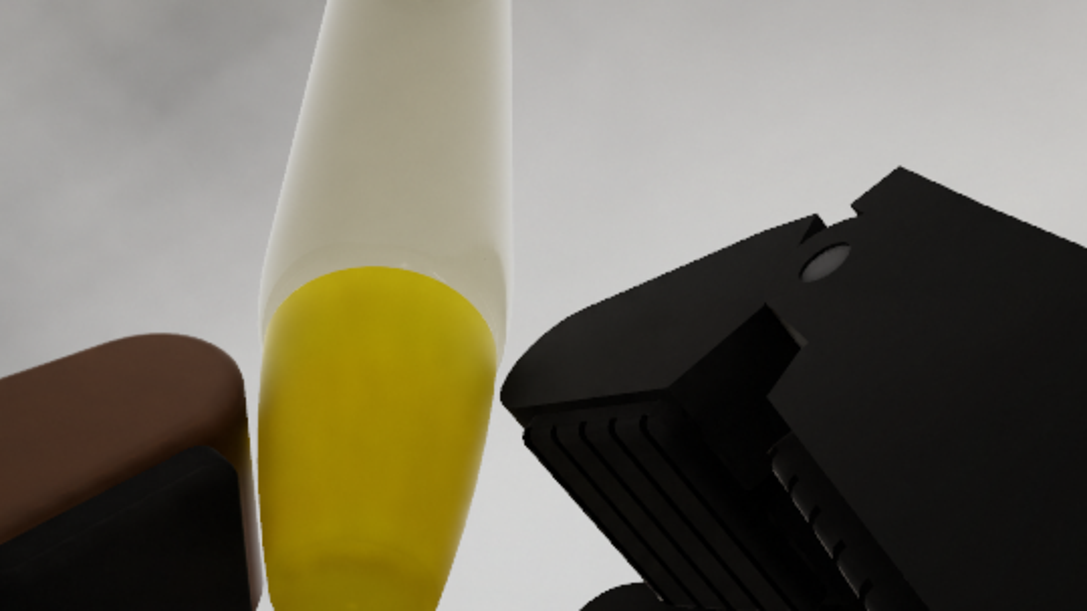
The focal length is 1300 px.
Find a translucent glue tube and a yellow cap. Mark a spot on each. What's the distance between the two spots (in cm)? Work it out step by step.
Translucent glue tube: at (434, 13), depth ~ 14.4 cm
Yellow cap: at (388, 408), depth ~ 9.9 cm
Difference in the image plane ~ 3.8 cm
Depth difference = 14.4 - 9.9 = 4.5 cm
Straight-line distance = sqrt(difference in the image plane**2 + depth difference**2) = sqrt(3.8**2 + 4.5**2) = 5.9 cm
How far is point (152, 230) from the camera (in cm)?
28.3
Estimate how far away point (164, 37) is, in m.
0.253
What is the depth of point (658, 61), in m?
0.254
